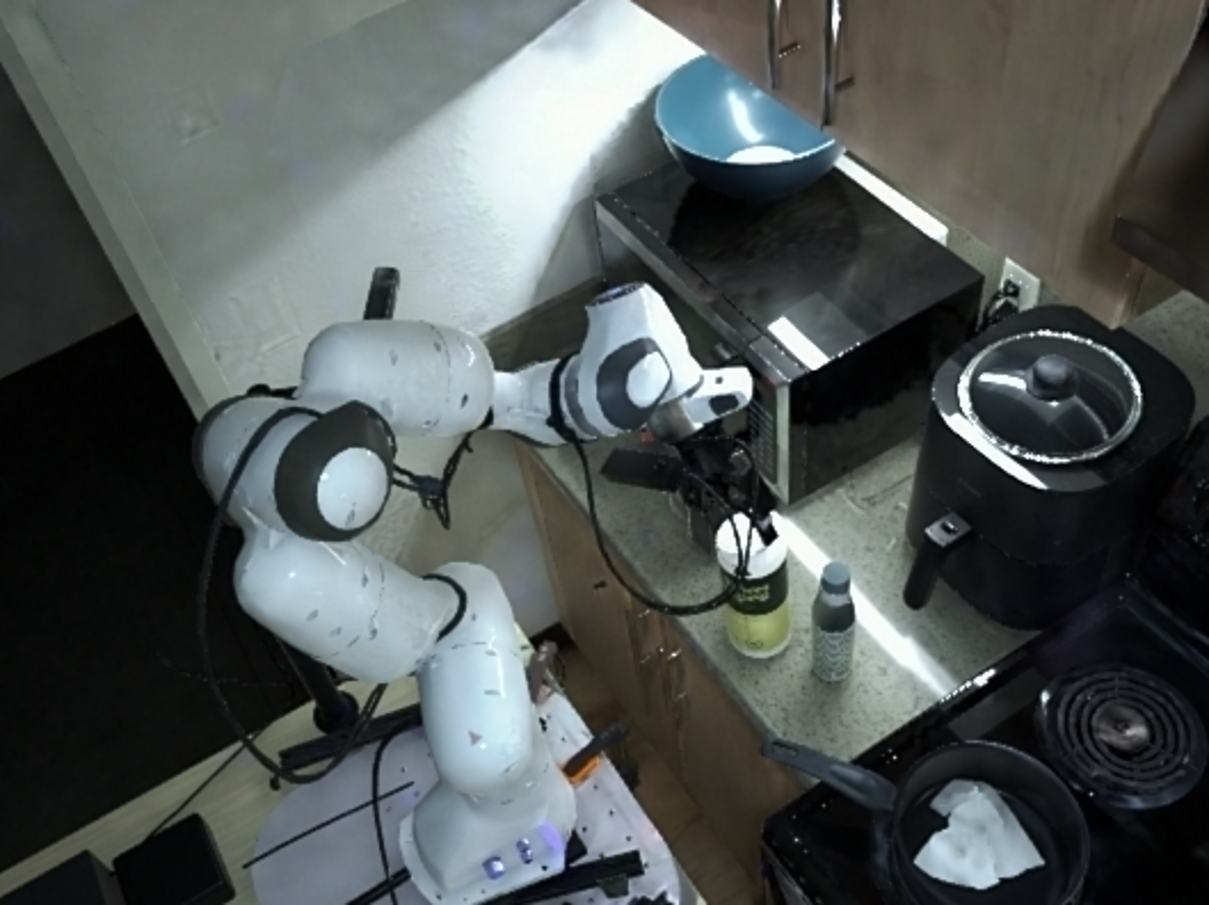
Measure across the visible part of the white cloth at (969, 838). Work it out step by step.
Actual span ≈ 11.9 cm
Opposite edges: (923, 869), (1012, 812)
Apparent span = sqrt((1012 - 923)^2 + (869 - 812)^2) = 106 px
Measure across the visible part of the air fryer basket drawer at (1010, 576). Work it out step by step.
Actual span ≈ 22.9 cm
Opposite edges: (907, 533), (1079, 605)
Apparent span = sqrt((1079 - 907)^2 + (605 - 533)^2) = 186 px
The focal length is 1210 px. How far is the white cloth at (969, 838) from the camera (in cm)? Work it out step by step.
Distance = focal length * actual span / apparent span = 1210 * 11.9 / 106 = 135.8 cm
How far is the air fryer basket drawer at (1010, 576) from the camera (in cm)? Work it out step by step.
Distance = focal length * actual span / apparent span = 1210 * 22.9 / 186 = 149.0 cm
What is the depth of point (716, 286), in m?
1.655
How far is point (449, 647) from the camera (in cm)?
121.7
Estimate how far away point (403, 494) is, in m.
2.078
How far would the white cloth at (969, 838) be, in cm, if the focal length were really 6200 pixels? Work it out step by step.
Distance = focal length * actual span / apparent span = 6200 * 11.9 / 106 = 696.0 cm
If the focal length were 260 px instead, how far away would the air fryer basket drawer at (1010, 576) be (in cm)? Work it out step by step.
Distance = focal length * actual span / apparent span = 260 * 22.9 / 186 = 32.0 cm
